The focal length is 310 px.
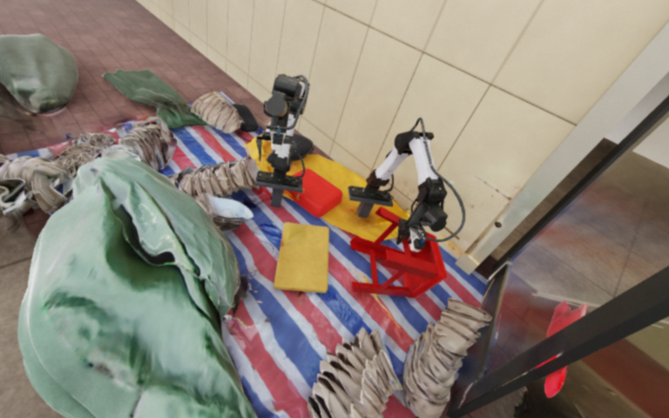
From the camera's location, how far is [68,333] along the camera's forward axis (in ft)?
2.020

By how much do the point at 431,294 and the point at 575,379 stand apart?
1.995 ft

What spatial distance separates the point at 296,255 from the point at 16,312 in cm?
96.1

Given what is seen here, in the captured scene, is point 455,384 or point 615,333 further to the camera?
point 455,384

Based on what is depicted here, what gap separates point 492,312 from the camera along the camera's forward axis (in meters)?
1.266

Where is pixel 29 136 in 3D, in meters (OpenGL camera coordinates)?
(-1.557, 0.369, -1.439)

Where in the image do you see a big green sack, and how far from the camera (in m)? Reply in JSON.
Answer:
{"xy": [158, 210], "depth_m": 0.894}

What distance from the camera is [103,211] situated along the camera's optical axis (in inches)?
32.39

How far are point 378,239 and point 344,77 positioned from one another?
3.072 feet

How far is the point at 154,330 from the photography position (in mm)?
724

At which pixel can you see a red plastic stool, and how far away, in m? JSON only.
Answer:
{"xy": [429, 274], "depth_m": 1.237}

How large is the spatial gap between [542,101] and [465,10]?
0.453 m

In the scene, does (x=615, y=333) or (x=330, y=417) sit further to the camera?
(x=330, y=417)

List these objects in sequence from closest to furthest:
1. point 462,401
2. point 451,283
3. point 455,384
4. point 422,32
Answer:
point 462,401 < point 455,384 < point 422,32 < point 451,283

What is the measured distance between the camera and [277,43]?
2.016 meters

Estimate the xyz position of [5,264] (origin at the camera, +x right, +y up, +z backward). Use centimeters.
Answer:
(-115.8, -19.5, -98.4)

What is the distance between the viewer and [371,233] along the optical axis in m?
1.577

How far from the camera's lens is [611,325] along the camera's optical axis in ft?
2.169

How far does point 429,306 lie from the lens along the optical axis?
4.503ft
